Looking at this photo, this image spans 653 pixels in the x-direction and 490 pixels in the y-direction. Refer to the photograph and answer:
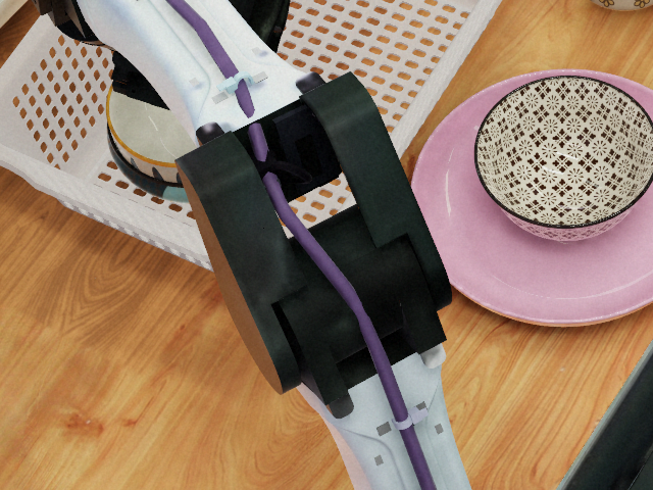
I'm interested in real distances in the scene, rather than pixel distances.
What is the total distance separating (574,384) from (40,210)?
383 millimetres

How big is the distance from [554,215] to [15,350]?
36.0 centimetres

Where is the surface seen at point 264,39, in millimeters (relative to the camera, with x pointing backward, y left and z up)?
(-1378, 36, 119)

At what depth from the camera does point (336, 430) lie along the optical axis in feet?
3.687

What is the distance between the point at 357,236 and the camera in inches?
42.88

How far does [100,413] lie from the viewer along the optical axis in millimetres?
1515

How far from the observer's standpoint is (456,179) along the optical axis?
62.05 inches

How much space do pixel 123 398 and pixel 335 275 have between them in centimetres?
47.4

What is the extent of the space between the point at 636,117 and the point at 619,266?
96 millimetres

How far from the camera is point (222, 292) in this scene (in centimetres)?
111.7

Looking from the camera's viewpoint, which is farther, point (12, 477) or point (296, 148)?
point (12, 477)

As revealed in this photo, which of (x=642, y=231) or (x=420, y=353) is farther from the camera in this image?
(x=642, y=231)

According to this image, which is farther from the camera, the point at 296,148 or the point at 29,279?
the point at 29,279

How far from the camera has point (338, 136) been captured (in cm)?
106.1

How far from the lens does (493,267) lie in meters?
1.537

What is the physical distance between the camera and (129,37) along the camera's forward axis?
3.814 ft

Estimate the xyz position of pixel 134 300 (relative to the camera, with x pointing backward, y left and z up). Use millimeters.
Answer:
(-1560, 126, -36)
